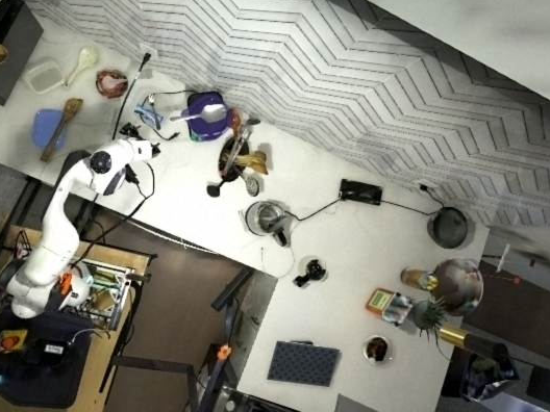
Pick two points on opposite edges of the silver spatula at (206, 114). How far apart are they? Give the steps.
True size: about 21.8 cm
Opposite edges: (170, 118), (226, 112)
Apparent size = sqrt((226 - 170)^2 + (118 - 112)^2) = 56 px
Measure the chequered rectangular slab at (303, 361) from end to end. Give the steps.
True size: about 29.2 cm
Opposite edges: (272, 358), (335, 365)
Apparent size = sqrt((335 - 272)^2 + (365 - 358)^2) = 63 px
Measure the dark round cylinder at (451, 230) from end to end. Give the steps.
True size: about 20.4 cm
Opposite edges: (434, 213), (463, 242)
Apparent size = sqrt((463 - 434)^2 + (242 - 213)^2) = 41 px
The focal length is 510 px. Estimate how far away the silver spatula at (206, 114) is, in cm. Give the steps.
Distance from the camera = focal length * true size / apparent size = 510 * 21.8 / 56 = 198.5 cm
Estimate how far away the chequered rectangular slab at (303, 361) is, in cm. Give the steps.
Distance from the camera = focal length * true size / apparent size = 510 * 29.2 / 63 = 236.4 cm
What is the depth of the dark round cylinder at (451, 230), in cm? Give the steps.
Distance from the camera = focal length * true size / apparent size = 510 * 20.4 / 41 = 253.8 cm
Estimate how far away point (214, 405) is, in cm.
227.6
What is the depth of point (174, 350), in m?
3.02
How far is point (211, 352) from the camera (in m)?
2.89
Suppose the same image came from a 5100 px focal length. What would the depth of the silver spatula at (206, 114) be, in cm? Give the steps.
Distance from the camera = focal length * true size / apparent size = 5100 * 21.8 / 56 = 1985.4 cm
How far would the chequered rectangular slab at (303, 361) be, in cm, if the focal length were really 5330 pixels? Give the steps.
Distance from the camera = focal length * true size / apparent size = 5330 * 29.2 / 63 = 2470.4 cm
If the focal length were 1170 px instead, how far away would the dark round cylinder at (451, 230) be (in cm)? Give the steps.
Distance from the camera = focal length * true size / apparent size = 1170 * 20.4 / 41 = 582.1 cm
